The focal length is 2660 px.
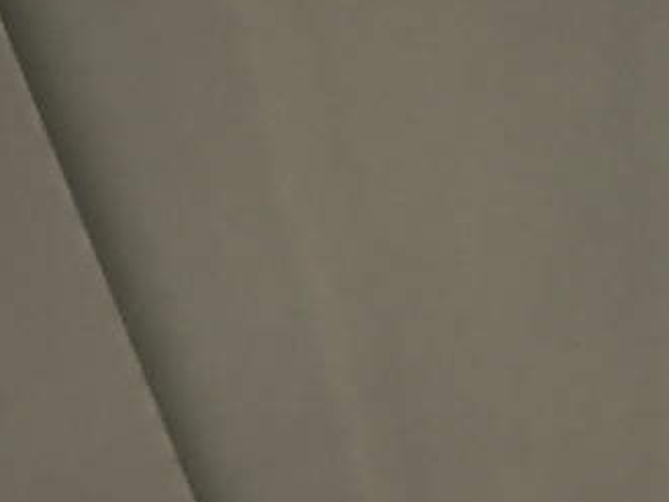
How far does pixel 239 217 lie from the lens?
0.478 metres

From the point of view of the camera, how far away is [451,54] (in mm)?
475

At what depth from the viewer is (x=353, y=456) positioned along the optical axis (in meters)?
0.577

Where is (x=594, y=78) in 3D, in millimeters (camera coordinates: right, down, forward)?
(50, -33, 510)

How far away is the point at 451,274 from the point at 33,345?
110mm

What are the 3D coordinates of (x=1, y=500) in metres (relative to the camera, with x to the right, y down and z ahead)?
(-0.062, 0.046, 0.493)

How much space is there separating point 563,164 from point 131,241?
0.104m

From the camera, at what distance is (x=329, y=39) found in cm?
45.1

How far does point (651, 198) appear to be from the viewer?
1.840 ft

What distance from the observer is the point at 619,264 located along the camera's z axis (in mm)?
576

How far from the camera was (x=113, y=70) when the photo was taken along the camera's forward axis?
0.425m

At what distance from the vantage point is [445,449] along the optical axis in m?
0.600

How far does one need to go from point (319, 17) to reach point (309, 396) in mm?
122

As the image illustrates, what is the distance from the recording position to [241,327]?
20.02 inches

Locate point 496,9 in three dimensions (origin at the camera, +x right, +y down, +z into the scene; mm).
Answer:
(29, -43, 472)
